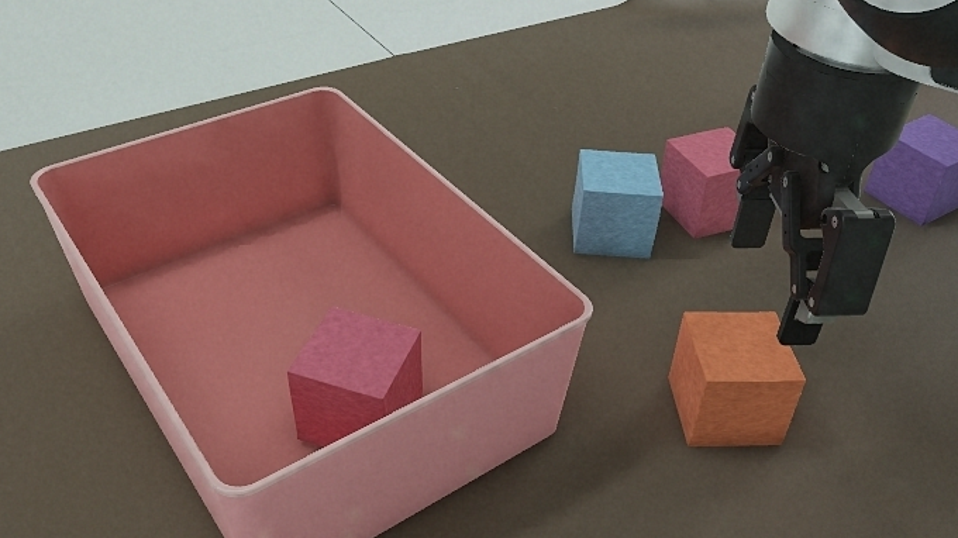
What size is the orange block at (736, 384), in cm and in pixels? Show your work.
True size ~ 8.6 cm
Edges: (735, 312), (737, 446)
Apparent size = sqrt((737 - 735)**2 + (446 - 312)**2) = 134 px
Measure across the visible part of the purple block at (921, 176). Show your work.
True size ~ 8.7 cm
Edges: (903, 213), (949, 125)
Apparent size = sqrt((949 - 903)**2 + (213 - 125)**2) = 99 px
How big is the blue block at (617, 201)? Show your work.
True size ~ 8.5 cm
Edges: (613, 256), (621, 152)
Apparent size = sqrt((621 - 613)**2 + (256 - 152)**2) = 104 px
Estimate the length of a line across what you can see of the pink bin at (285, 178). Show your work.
True size ~ 24.1 cm
Edges: (139, 392), (471, 200)
Apparent size = sqrt((471 - 139)**2 + (392 - 200)**2) = 384 px
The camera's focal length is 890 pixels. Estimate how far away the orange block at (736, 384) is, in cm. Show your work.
Depth = focal length * true size / apparent size = 890 * 8.6 / 134 = 57.1 cm
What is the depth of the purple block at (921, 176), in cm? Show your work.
Depth = focal length * true size / apparent size = 890 * 8.7 / 99 = 78.2 cm
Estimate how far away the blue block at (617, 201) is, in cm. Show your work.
Depth = focal length * true size / apparent size = 890 * 8.5 / 104 = 72.7 cm
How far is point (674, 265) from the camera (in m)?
0.719
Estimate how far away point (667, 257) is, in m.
0.727
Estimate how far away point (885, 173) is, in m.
0.782
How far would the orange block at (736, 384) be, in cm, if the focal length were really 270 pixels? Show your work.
Depth = focal length * true size / apparent size = 270 * 8.6 / 134 = 17.3 cm
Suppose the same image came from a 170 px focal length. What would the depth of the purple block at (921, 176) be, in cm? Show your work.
Depth = focal length * true size / apparent size = 170 * 8.7 / 99 = 14.9 cm
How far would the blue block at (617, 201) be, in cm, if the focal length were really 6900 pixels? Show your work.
Depth = focal length * true size / apparent size = 6900 * 8.5 / 104 = 563.9 cm
